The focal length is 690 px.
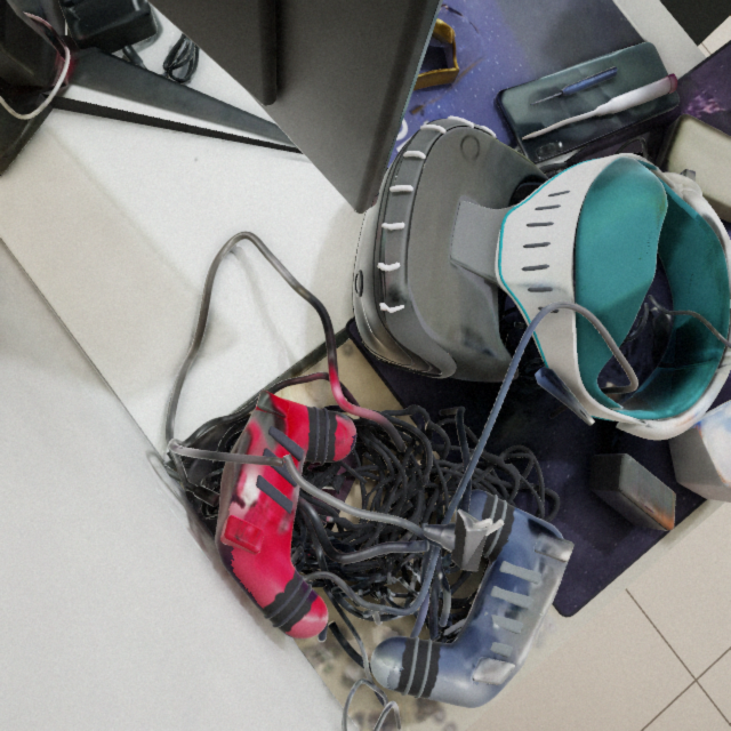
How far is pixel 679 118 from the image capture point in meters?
0.63

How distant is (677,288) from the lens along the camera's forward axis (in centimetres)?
61.0

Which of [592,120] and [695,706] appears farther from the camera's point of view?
[695,706]

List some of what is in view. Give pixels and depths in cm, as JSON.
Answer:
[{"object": "blue game controller", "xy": [481, 648], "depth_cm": 48.5}, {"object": "red game controller", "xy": [242, 509], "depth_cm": 46.0}, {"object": "dark grey block", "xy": [636, 488], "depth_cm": 53.2}]

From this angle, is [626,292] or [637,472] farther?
[637,472]

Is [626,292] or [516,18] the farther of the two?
[516,18]

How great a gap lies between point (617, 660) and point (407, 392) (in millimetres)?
1009

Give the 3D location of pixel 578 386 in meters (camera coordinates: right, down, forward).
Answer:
(0.152, 0.015, 0.493)

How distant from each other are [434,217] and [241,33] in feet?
0.66

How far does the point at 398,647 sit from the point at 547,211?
32.7 centimetres

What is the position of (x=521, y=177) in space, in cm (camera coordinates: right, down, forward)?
(12.4, -14.9, 54.8)

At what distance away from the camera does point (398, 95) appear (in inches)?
11.79

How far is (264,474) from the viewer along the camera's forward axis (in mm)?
477

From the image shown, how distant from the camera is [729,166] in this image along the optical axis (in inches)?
24.53

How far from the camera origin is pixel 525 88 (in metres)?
0.63

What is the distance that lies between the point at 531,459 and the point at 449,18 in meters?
0.41

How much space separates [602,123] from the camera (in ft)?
2.08

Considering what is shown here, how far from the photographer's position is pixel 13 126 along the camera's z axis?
0.58m
